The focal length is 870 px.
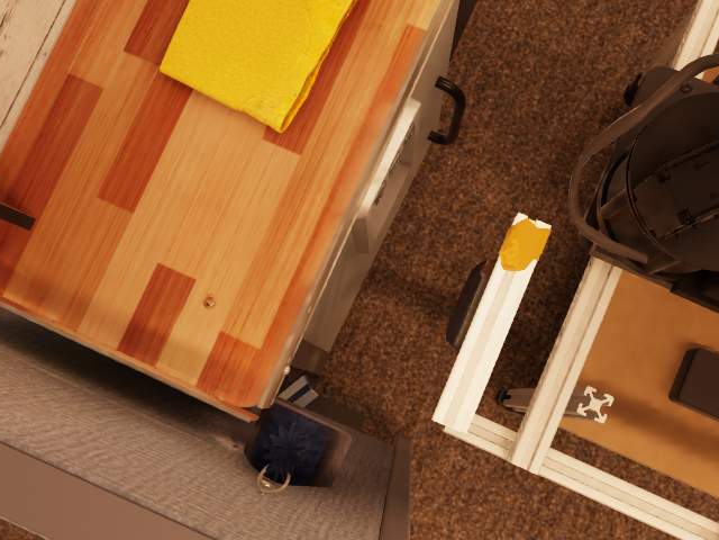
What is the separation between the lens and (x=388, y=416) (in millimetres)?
1090

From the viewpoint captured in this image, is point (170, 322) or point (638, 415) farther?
point (638, 415)

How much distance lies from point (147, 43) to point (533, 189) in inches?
25.06

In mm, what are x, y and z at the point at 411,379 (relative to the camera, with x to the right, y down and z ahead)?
(66, 138, 1095)

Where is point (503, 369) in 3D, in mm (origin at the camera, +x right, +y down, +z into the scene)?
(181, 125, 1093)

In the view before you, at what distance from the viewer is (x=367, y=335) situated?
1.105 metres

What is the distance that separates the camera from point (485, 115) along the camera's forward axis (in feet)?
3.739

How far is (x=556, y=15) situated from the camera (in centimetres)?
115.5

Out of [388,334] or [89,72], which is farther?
[388,334]

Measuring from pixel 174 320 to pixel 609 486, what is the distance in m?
0.312

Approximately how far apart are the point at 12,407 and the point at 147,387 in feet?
0.756

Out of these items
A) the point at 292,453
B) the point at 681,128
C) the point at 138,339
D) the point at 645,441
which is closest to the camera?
the point at 681,128

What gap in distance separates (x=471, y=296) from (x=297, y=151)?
0.512ft

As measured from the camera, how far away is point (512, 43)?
45.35 inches

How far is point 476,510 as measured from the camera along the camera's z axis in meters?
1.070

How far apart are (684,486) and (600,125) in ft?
1.517

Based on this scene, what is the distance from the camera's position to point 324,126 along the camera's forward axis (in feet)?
1.962

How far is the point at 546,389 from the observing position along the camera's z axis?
1.858 feet

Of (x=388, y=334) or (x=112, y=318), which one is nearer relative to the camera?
(x=112, y=318)

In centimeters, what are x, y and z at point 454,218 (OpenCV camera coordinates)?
(12.2, -6.6, 112.2)

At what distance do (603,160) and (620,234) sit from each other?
627mm

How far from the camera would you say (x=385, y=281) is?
1114mm

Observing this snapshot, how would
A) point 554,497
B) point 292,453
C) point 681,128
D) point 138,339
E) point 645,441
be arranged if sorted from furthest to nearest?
point 554,497 > point 645,441 > point 138,339 > point 292,453 > point 681,128
